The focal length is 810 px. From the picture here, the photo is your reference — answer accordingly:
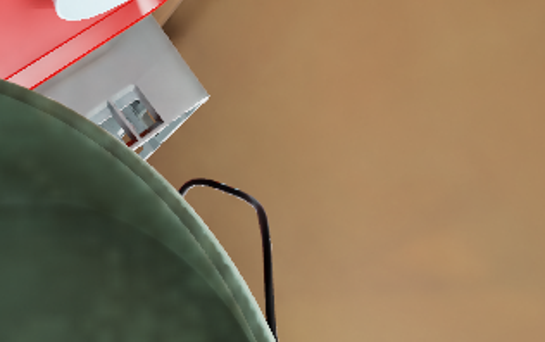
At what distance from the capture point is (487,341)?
874 millimetres

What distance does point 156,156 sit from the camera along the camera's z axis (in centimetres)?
105.8

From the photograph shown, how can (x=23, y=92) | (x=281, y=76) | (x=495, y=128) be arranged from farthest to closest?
1. (x=281, y=76)
2. (x=495, y=128)
3. (x=23, y=92)

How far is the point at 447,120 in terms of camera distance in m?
0.74

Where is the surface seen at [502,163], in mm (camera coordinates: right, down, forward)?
(207, -7, 731)

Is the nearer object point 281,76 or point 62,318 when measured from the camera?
point 62,318

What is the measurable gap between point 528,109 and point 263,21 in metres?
0.28

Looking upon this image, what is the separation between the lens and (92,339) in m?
0.14

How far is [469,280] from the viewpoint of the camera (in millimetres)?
839

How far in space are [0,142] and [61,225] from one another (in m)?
0.03

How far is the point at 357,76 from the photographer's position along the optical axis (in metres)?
0.78

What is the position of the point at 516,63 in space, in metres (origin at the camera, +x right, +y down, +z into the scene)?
(0.199, -0.088, 0.666)

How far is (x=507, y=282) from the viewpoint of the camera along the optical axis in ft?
2.65

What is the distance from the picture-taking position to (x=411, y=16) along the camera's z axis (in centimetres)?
70.2

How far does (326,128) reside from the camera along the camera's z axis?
2.756ft

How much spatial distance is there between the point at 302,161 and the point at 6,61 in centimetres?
38.7

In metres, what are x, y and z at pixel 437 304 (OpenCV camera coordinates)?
(0.182, 0.148, 0.890)

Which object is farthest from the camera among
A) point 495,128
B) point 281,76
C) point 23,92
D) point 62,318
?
point 281,76

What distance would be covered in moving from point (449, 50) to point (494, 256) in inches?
8.79

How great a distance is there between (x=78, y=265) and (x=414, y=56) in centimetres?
61.6

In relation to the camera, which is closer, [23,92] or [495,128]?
[23,92]

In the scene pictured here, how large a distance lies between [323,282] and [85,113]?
415 mm
